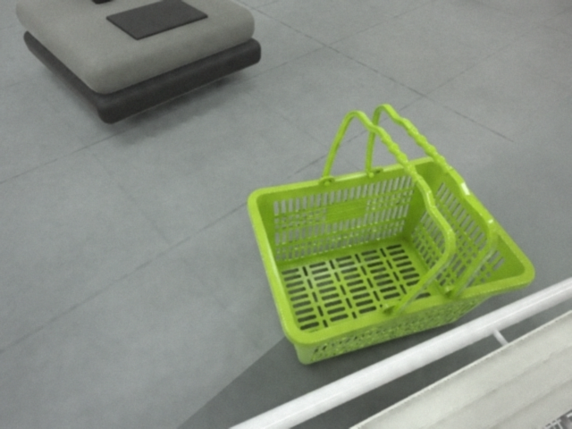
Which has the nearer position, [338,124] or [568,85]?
[338,124]

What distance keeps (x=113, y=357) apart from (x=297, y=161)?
0.560 m

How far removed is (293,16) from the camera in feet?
4.798

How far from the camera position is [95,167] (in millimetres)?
886

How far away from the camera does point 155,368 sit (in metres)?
0.594

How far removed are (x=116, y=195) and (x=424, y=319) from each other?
0.659 m

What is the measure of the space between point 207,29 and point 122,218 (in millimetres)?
512

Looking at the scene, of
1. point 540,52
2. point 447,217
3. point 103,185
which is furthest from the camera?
point 540,52

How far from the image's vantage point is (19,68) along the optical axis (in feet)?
3.809

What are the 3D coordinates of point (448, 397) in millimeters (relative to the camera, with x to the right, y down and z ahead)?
(91, 103, 215)

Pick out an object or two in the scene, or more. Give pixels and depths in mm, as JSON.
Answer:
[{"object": "green basket", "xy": [448, 297], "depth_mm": 480}, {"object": "snack rack", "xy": [451, 343], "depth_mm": 241}]

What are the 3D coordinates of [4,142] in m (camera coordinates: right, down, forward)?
(-0.687, -0.175, 0.934)

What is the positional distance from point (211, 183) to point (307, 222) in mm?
301

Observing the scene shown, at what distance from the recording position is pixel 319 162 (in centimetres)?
92.0

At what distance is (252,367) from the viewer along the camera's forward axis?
59.9 centimetres

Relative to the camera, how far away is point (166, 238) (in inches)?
29.88

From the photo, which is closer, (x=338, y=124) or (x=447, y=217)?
(x=447, y=217)

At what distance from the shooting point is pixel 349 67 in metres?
1.221
